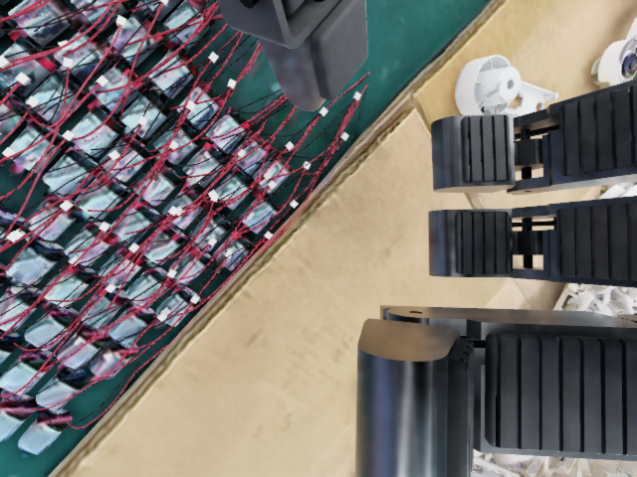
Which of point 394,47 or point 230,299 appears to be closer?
point 230,299

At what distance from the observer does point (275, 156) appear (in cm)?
20.3

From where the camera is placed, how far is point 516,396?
62 millimetres

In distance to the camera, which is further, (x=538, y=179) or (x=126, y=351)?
(x=126, y=351)

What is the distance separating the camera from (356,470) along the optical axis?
48 millimetres

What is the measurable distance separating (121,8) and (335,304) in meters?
0.204

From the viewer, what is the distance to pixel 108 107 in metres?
0.167

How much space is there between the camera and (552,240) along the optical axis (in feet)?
0.347

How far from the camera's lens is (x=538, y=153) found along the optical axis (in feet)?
0.362

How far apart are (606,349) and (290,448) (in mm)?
262

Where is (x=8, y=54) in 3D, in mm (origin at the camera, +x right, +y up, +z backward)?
(-138, 82, -150)

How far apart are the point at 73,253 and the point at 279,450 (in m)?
0.203

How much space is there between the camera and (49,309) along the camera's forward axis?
182mm

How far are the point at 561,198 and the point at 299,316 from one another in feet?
0.873

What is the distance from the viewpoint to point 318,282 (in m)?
0.225

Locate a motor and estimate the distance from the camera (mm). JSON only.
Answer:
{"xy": [21, 224], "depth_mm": 169}

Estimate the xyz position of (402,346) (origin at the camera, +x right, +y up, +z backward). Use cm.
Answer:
(1.3, -1.6, -5.0)

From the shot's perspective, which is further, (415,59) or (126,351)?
(415,59)
